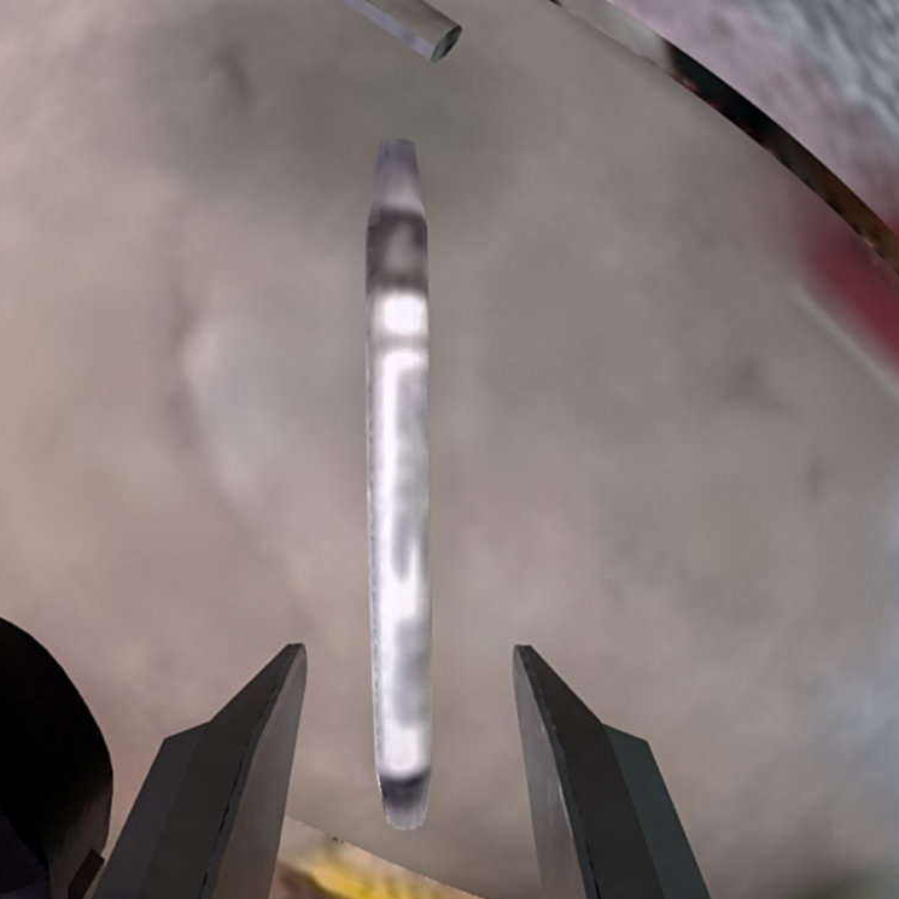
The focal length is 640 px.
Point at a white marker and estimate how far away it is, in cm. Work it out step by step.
Position in the image: (397, 191)
Endpoints: (366, 470), (430, 469)
Apparent span = √((430 − 366)² + (470 − 469)²) = 64 px
Actual span ≈ 1.0 cm
Depth = focal length × actual span ÷ apparent span = 640 × 1.0 ÷ 64 = 10.0 cm
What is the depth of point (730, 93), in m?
0.092
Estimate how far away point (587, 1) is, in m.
0.091
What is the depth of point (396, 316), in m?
0.096
